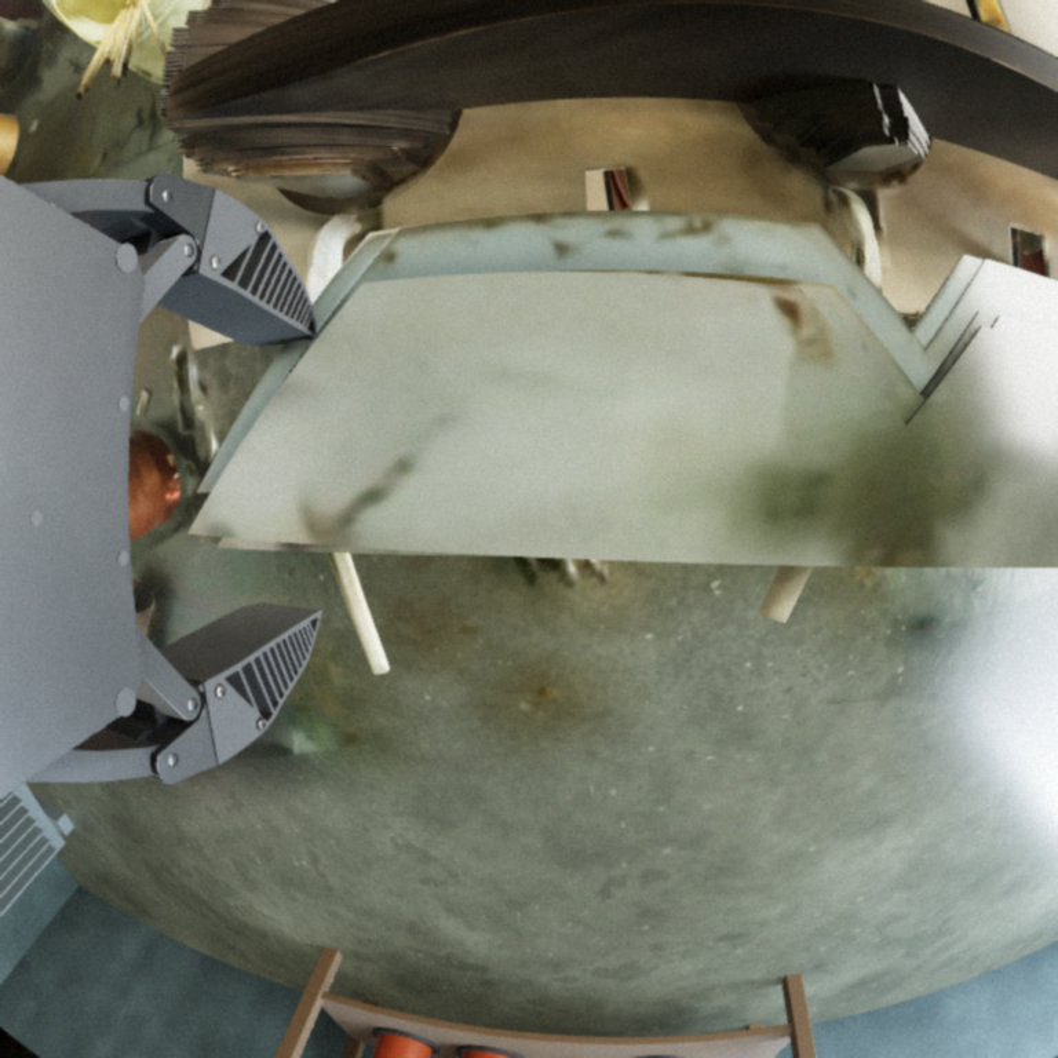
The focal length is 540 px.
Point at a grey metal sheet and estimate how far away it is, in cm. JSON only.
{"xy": [565, 463], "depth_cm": 14.6}
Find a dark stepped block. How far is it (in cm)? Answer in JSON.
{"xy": [828, 124], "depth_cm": 12.4}
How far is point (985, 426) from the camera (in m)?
0.129
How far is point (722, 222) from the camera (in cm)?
13.2
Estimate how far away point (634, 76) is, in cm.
13.2
